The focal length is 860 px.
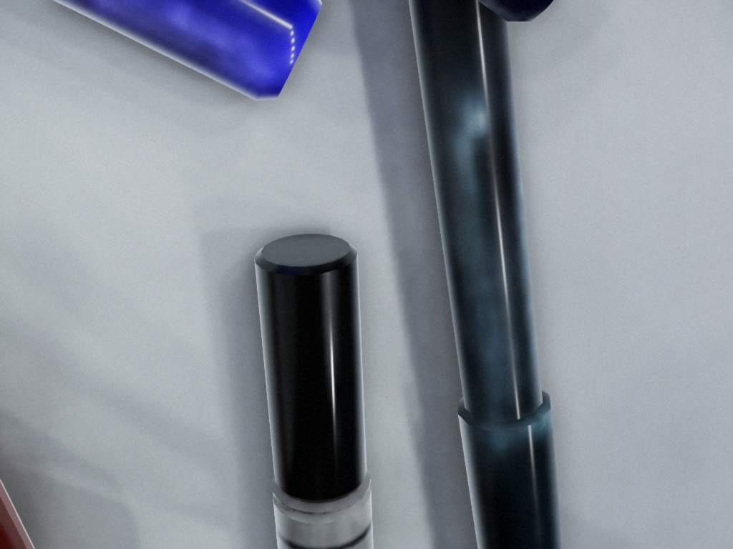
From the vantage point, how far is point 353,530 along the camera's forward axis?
0.09 metres

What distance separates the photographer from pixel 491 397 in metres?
0.09

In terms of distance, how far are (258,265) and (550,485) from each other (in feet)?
0.13

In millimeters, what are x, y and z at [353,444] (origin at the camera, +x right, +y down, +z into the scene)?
(-1, 18, 90)

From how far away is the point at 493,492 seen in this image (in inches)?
3.63

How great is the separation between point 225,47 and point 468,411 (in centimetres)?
4.5

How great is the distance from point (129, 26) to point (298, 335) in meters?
0.03

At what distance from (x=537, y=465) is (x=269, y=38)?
2.03 inches

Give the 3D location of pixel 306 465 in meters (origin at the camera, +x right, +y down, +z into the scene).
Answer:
(-0.006, 0.020, 0.088)

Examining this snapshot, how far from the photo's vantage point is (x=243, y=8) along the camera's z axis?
0.07 meters

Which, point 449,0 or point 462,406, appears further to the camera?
point 462,406

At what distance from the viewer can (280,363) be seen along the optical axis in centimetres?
8.5

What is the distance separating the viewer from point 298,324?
3.23 inches

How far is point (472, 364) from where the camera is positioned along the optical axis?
8.7 cm

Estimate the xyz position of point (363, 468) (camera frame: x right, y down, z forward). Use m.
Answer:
(0.000, 0.021, 0.093)

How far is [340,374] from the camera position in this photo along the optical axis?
0.09 meters

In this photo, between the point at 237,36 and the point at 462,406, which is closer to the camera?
the point at 237,36

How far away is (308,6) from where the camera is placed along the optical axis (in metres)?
0.07

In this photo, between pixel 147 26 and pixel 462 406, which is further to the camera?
pixel 462 406
